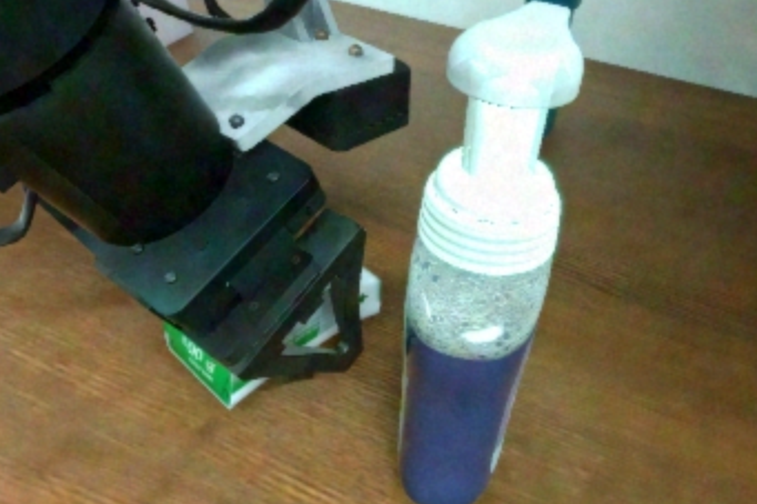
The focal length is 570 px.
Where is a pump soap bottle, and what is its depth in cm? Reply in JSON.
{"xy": [442, 447], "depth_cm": 20.1}
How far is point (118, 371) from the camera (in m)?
0.264
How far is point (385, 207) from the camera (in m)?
0.387
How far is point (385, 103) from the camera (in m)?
0.222
